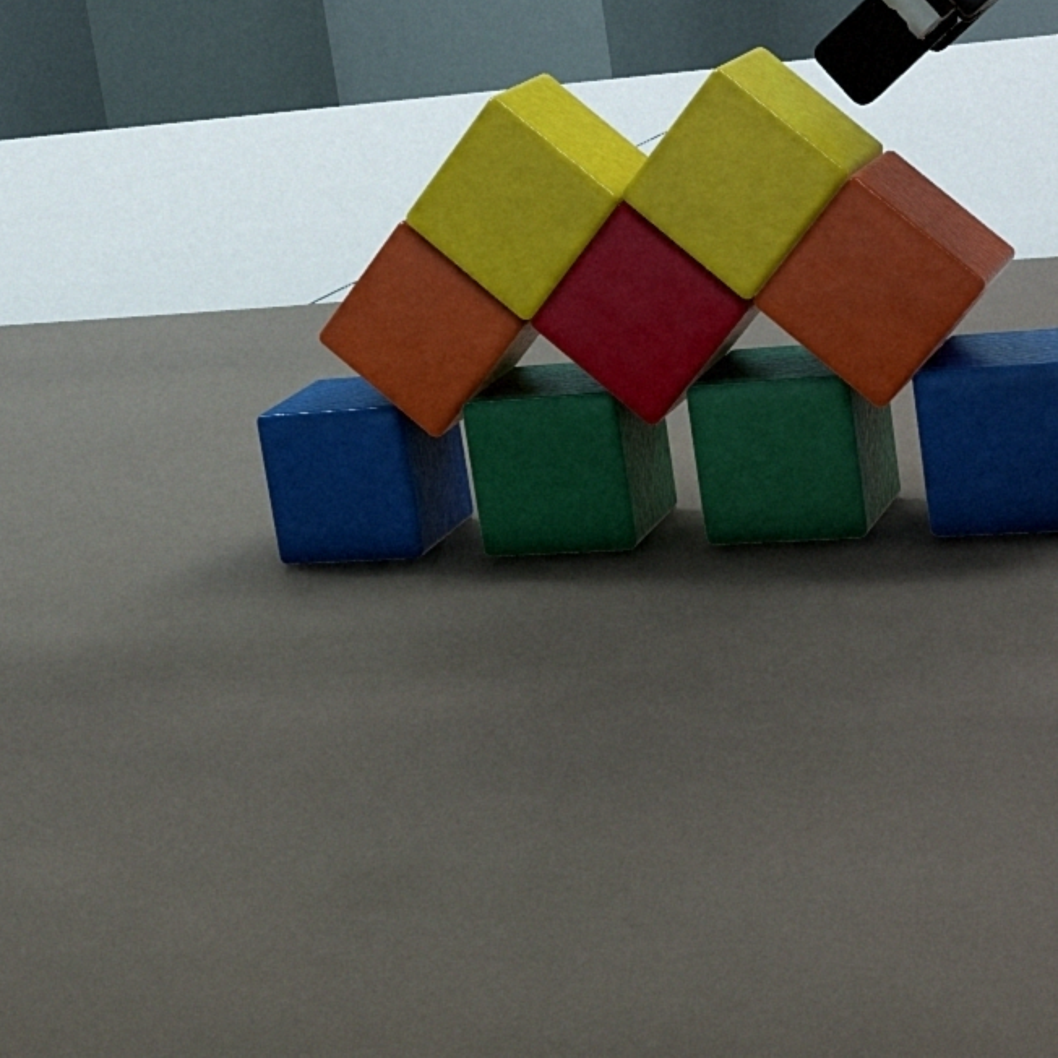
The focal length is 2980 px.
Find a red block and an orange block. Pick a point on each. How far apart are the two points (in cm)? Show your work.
Red block: pixel (627, 338), depth ≈ 87.3 cm
Orange block: pixel (849, 284), depth ≈ 84.3 cm
Difference across the image ≈ 6.3 cm
Depth difference = 87.3 − 84.3 = 3.0 cm
Straight-line distance = √(difference across the image² + depth difference²) = √(6.3² + 3.0²) = 7.0 cm
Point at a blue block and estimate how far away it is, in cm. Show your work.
Position in the image: (399, 494)
Edge pixels: (267, 484), (463, 453)
Apparent span = √((463 − 267)² + (484 − 453)²) = 198 px
Physical span ≈ 6.5 cm
Depth = focal length × physical span / apparent span = 2980 × 6.5 / 198 = 97.8 cm
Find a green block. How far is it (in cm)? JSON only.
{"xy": [619, 473], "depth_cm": 88.5}
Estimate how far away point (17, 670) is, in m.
0.868
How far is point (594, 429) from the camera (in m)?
0.884
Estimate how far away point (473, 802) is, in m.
0.699
